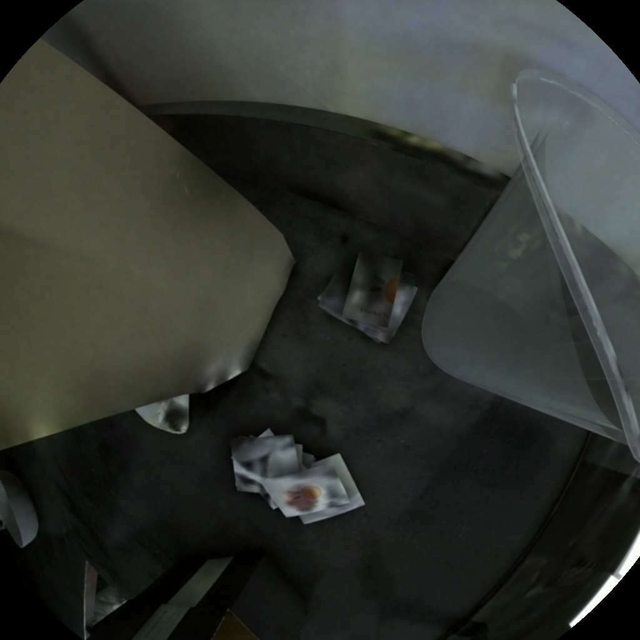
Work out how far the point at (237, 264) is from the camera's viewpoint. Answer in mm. 156
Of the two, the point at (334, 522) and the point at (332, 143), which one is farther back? point at (334, 522)
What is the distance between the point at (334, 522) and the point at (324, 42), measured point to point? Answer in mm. 339
